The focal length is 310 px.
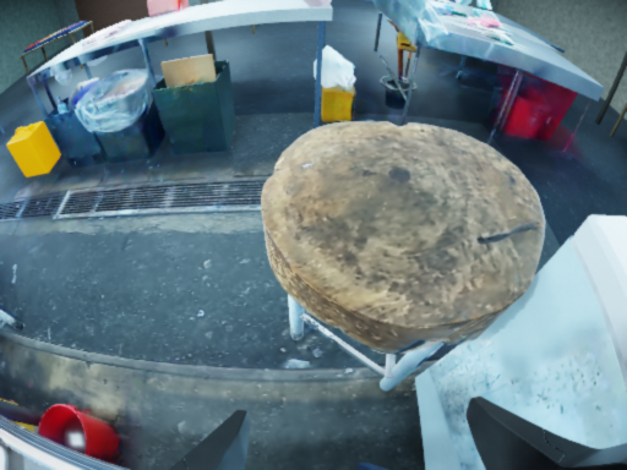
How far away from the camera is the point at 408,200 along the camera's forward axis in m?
0.490

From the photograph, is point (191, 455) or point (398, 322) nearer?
point (191, 455)

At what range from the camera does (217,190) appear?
5.703 feet

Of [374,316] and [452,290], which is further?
[452,290]

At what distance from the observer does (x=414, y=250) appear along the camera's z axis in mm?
428

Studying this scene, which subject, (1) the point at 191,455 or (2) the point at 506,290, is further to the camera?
(2) the point at 506,290

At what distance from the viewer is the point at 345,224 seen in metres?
0.456

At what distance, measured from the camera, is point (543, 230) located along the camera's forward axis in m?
0.452

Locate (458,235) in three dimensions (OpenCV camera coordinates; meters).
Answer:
(0.230, 0.001, 0.447)

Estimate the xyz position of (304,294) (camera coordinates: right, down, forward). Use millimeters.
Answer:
(-13, 86, 439)

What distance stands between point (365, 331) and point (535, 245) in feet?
1.083

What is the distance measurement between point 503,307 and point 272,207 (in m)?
0.377

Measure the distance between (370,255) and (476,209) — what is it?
0.229m

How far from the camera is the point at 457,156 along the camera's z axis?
0.585 metres

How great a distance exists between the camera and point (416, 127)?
2.118 ft

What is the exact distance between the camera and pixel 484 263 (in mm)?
410

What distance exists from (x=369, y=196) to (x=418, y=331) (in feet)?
0.760
